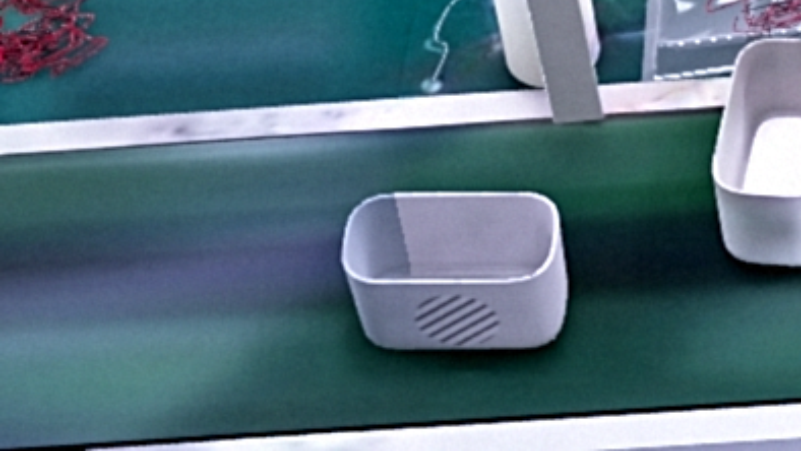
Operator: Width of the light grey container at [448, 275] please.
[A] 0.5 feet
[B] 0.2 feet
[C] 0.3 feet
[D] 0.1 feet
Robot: A
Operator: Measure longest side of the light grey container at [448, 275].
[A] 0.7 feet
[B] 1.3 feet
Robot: A
